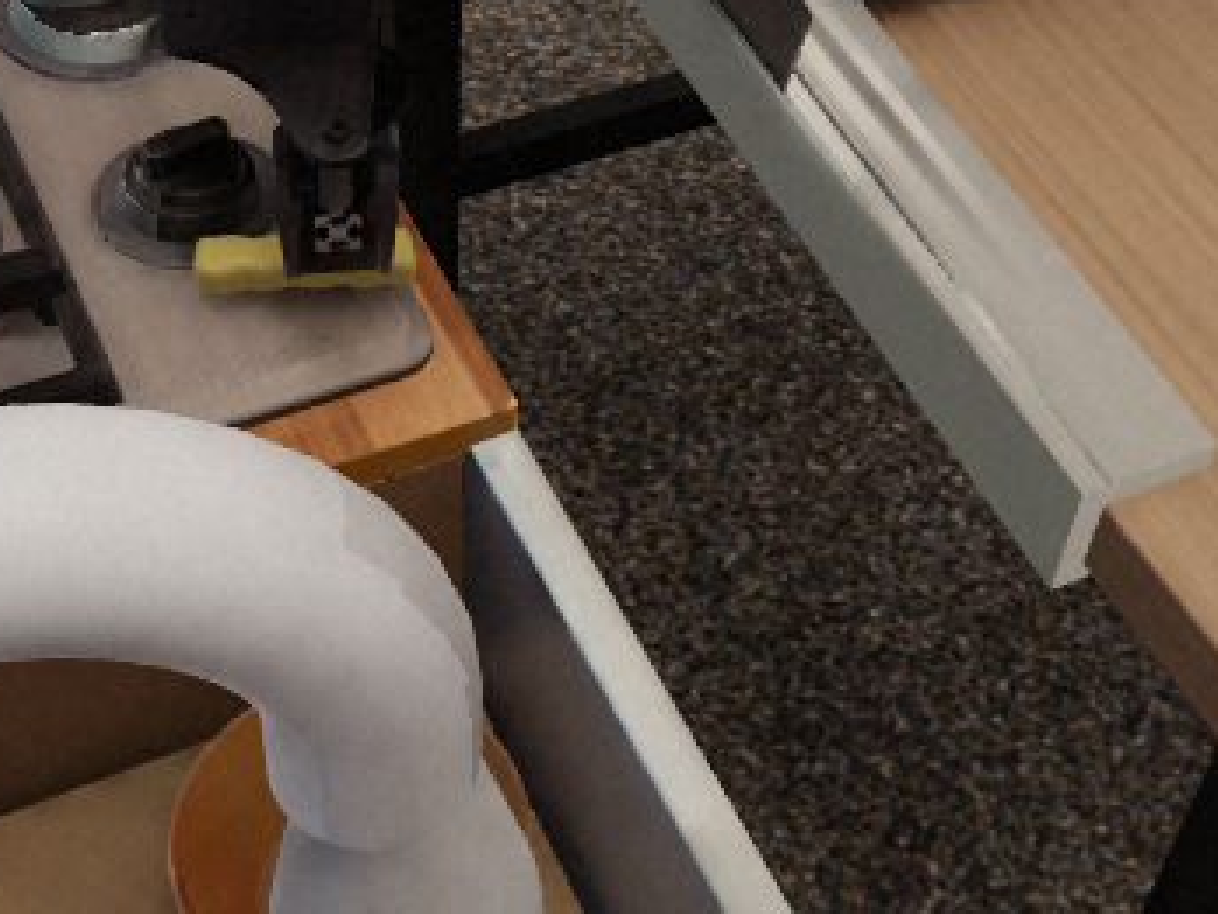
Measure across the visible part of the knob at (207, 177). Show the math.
Physical span ≈ 3.6 cm
Edge pixels: (119, 207), (255, 162)
Span in pixels = √((255 − 119)² + (207 − 162)²) = 143 px
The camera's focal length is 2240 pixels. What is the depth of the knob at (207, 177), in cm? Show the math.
Distance from the camera = focal length × physical span / span in pixels = 2240 × 3.6 / 143 = 56.4 cm
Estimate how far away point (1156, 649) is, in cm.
54.1
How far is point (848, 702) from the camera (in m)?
1.126
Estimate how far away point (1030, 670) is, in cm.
114.8
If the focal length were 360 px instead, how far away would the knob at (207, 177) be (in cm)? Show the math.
Distance from the camera = focal length × physical span / span in pixels = 360 × 3.6 / 143 = 9.1 cm
